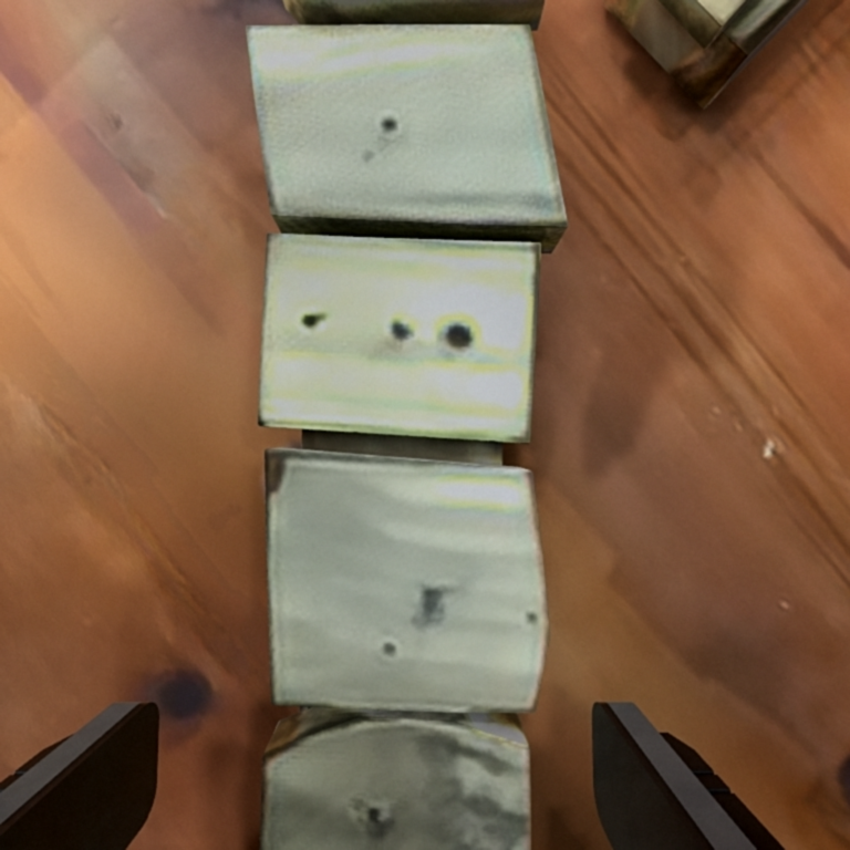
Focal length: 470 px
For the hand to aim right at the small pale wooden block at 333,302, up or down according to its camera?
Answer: Head up to aim at the small pale wooden block at 333,302.
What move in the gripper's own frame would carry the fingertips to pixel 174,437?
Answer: The fingertips need to go 3.0 inches left, 2.5 inches up and 2.4 inches forward.
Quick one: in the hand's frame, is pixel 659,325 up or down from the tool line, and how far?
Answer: Go 4.0 inches up.
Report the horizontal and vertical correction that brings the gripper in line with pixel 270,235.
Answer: About 1.1 inches left and 4.3 inches up.
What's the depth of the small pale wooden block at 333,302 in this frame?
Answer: Around 4.3 inches.
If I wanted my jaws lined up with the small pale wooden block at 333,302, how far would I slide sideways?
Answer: Close to 0.5 inches left.
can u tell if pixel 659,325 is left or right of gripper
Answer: Pixel 659,325? right.
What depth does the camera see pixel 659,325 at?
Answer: Pixel 659,325 sits about 6.3 inches away.
